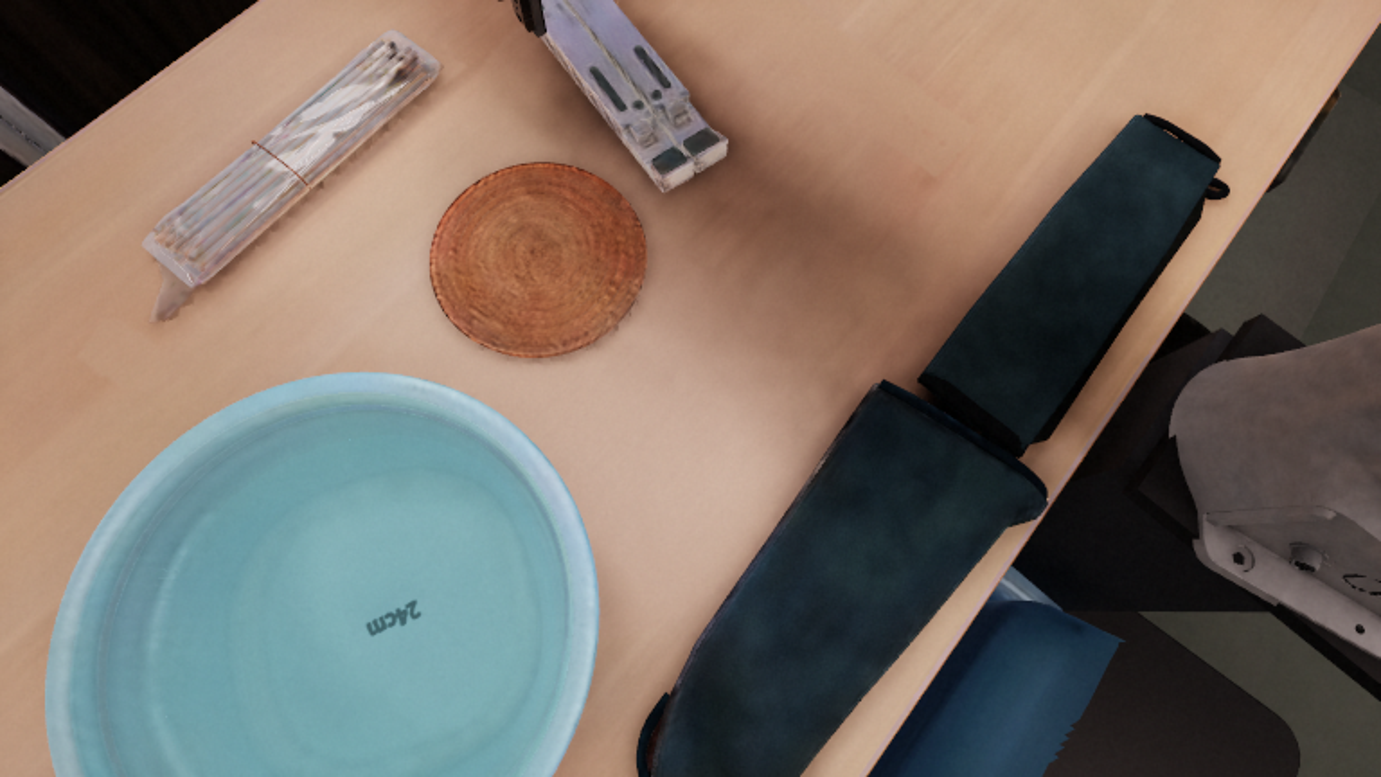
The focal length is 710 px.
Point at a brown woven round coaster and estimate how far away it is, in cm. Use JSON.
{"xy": [534, 234], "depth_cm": 50.4}
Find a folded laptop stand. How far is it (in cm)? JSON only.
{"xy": [666, 141], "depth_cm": 52.8}
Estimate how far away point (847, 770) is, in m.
0.416
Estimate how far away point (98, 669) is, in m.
0.343
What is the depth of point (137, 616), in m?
0.363
